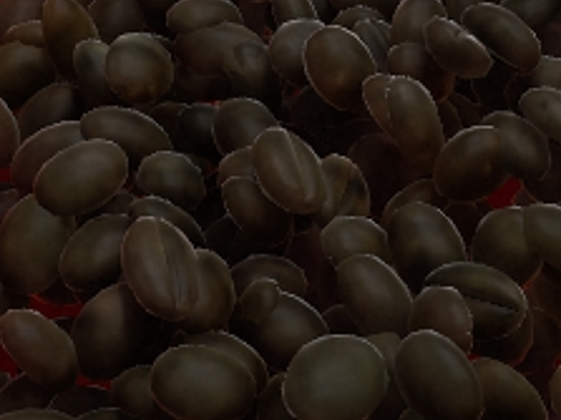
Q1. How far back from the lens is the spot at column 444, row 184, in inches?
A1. 5.2

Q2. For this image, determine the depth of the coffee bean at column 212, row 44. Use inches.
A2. 5.7

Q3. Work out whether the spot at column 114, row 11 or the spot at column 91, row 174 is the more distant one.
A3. spot at column 114, row 11

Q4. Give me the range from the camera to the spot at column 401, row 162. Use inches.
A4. 5.5

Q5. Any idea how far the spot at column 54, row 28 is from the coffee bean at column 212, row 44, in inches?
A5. 0.7

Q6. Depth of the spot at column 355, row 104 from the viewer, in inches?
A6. 5.4

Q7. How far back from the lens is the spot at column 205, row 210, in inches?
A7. 5.7

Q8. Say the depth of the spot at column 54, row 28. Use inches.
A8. 5.7

